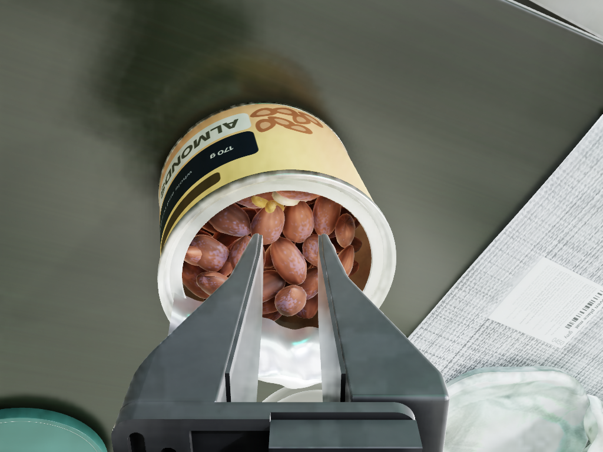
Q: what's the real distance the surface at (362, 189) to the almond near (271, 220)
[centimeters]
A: 3.5
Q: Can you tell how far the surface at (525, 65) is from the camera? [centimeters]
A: 27.4
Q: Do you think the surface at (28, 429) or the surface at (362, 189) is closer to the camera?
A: surface at (362, 189)
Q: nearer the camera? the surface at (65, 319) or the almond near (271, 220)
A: almond near (271, 220)
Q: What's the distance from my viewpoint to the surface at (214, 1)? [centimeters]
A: 23.5
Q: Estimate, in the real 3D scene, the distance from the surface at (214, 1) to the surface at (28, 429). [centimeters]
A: 23.0
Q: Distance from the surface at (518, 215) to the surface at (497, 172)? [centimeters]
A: 2.8
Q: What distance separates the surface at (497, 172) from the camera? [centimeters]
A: 30.2
